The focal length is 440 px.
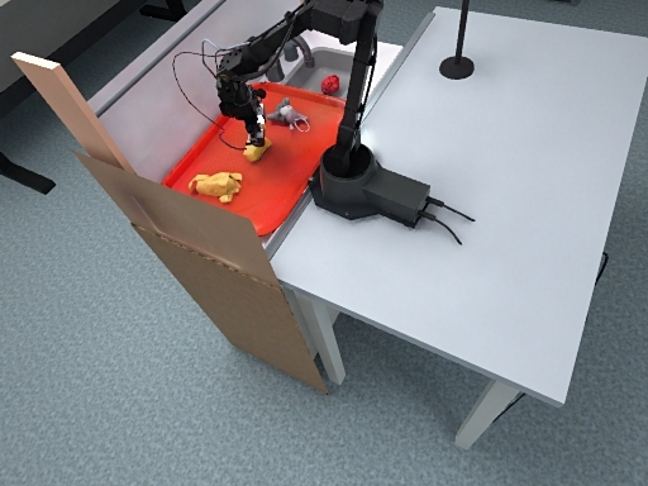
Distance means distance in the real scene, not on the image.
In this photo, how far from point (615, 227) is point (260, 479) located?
1484mm

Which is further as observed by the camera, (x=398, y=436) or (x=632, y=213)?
(x=632, y=213)

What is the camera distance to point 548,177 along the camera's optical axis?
2.683ft

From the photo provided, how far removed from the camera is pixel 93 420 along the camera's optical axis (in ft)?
4.730

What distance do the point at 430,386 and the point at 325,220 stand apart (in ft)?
2.613

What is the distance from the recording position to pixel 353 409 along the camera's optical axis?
1.356m

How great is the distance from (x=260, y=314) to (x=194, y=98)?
0.497 meters

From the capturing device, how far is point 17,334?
1.662 meters

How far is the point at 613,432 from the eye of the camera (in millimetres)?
1233

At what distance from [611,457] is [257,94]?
131.6 centimetres

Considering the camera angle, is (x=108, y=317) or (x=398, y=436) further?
(x=108, y=317)

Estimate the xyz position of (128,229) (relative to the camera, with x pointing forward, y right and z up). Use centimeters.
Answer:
(188.1, -84.0, 5.7)

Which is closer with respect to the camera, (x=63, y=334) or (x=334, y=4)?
(x=334, y=4)

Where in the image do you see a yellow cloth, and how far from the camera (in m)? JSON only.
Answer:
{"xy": [219, 186], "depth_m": 0.883}

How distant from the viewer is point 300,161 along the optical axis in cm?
93.3

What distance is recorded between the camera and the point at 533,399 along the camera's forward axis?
1306mm

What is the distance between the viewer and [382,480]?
1.240 metres

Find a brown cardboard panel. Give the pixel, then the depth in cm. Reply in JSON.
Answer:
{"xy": [252, 323], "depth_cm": 110.7}

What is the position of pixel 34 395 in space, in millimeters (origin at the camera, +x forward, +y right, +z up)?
(1517, -1002, -528)

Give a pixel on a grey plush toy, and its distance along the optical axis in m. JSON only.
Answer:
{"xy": [289, 117], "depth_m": 0.974}
